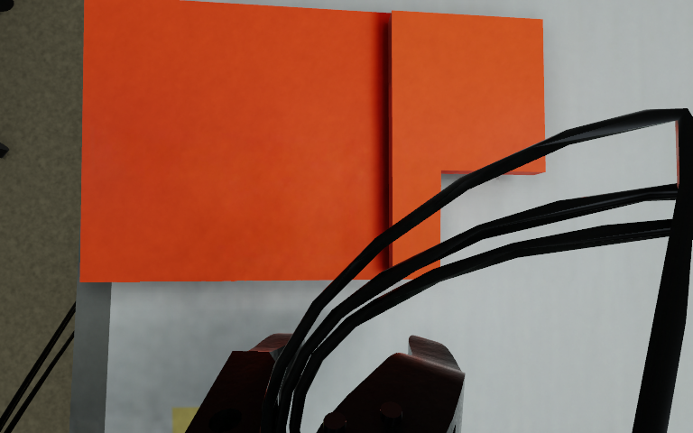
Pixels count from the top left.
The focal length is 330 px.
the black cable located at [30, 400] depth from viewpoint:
0.267 metres.
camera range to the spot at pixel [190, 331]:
0.133 metres.
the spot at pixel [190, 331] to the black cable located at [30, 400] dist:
0.254 metres.
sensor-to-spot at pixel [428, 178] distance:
0.123 metres.
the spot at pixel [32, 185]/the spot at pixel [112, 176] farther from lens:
The spot at pixel [32, 185].
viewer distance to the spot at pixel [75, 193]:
0.830 metres.
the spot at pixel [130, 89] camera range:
0.124 metres.
